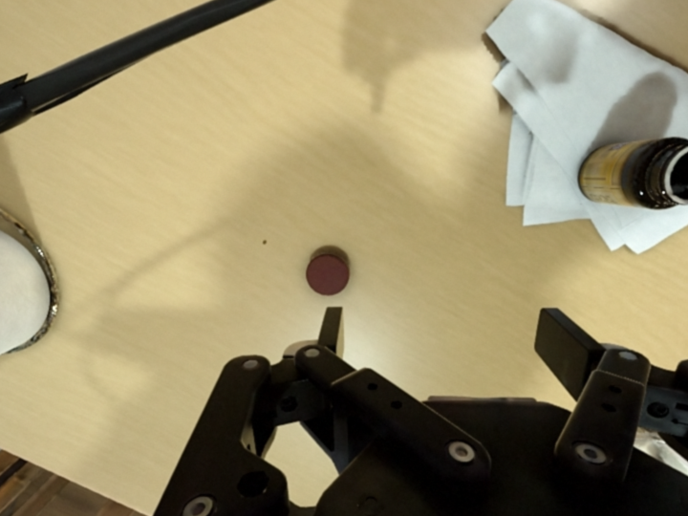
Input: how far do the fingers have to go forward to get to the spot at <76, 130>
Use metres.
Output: 0.169 metres
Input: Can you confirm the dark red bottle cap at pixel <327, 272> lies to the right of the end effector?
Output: No
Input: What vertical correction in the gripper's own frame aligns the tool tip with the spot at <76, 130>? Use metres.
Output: Up 0.093 metres
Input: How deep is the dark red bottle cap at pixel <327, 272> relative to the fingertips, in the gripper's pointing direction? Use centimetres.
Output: 14.9 centimetres
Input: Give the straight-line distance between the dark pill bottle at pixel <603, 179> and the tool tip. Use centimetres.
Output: 18.8 centimetres
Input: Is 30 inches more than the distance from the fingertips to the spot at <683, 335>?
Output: Yes
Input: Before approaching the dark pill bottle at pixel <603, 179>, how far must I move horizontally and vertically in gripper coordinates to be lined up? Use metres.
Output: Right 0.138 metres, up 0.056 metres
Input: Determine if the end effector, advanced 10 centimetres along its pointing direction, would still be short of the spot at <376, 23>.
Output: Yes
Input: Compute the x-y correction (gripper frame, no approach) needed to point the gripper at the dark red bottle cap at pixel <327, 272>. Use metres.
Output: Left 0.070 metres, down 0.029 metres
